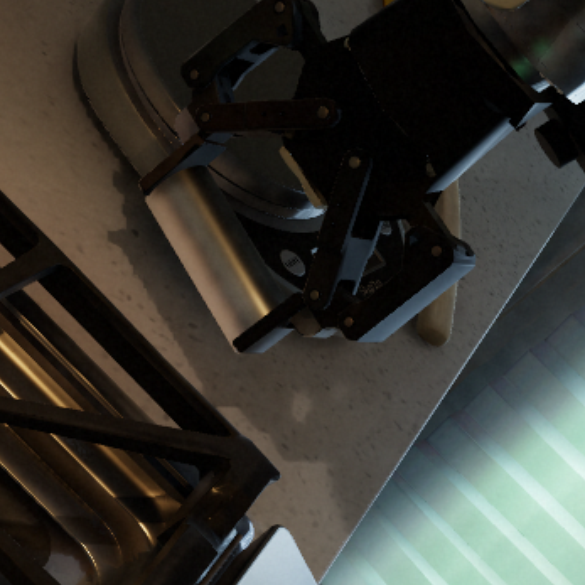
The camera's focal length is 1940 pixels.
* **depth of the small silver cylinder at (250, 290) (inches):** 32.6
* **farther from viewpoint pixel (216, 12) vs pixel (265, 125):** pixel (216, 12)
* **pixel (194, 5) camera range (inches):** 38.2
* **measured distance pixel (21, 218) to the small silver cylinder at (250, 290) (inches):** 4.3
